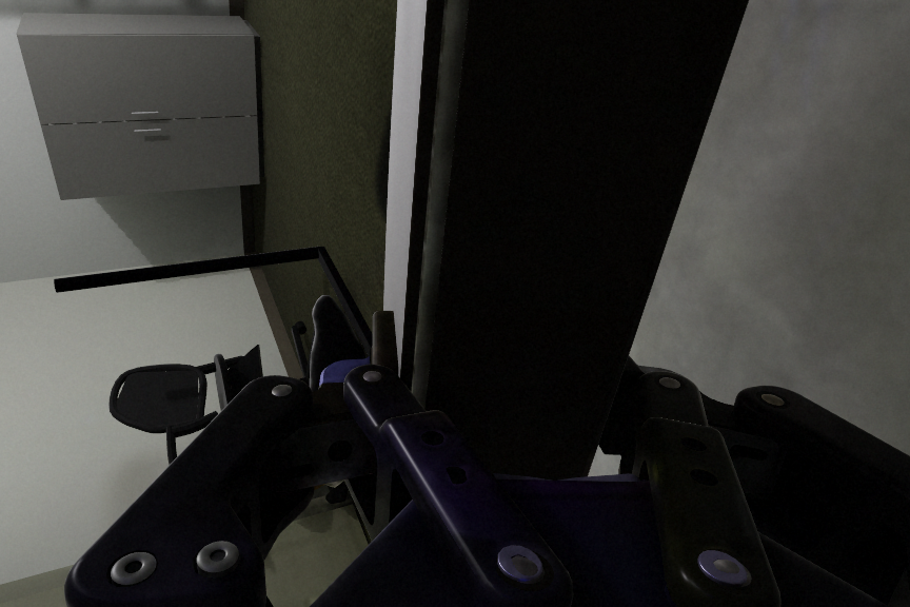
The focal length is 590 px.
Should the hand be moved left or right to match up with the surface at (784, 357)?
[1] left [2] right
[2]
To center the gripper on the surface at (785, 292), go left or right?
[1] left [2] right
[2]
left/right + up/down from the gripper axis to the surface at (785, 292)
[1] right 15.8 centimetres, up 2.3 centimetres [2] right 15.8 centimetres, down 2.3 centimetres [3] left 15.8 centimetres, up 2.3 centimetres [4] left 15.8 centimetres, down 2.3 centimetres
[2]
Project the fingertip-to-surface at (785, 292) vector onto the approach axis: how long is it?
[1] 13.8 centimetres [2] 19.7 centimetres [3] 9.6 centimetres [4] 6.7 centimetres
[3]
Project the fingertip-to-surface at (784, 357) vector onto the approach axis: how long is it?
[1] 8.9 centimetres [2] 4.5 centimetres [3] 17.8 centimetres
[1]
